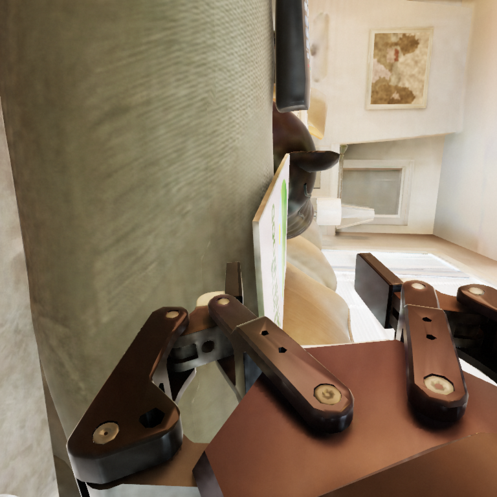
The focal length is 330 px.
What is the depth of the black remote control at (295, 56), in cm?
27.2
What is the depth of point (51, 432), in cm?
47.3
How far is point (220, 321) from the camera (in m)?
0.110
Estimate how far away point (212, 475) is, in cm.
6.4
